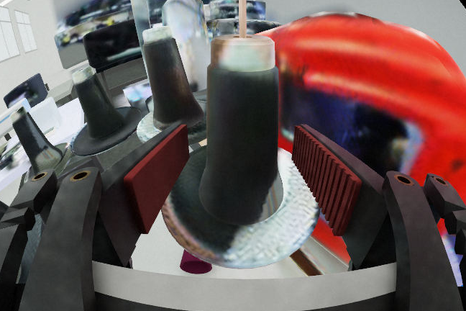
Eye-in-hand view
Prompt: Is the dark grey cone at (98, 106) inside 37 centimeters of the manipulator's finger tips?
Response: Yes.

Prompt: Work out how far left or right pixel (146, 133) is from the claw. No need to be exact.
Response: 11 centimeters to the left.

Prompt: how far r the fingers from pixel (94, 103)
No need to be exact.
Response: 23 centimeters.

Prompt: Pixel (415, 153) left of the gripper?
Response: No.

Prompt: Can you tell how far pixel (415, 153) is from the camera? No need to be exact.
Response: 12 centimeters.

Prompt: Tell me whether the jaws would still fall short of pixel (146, 133) once pushed 6 centimeters along their axis.
Response: Yes.

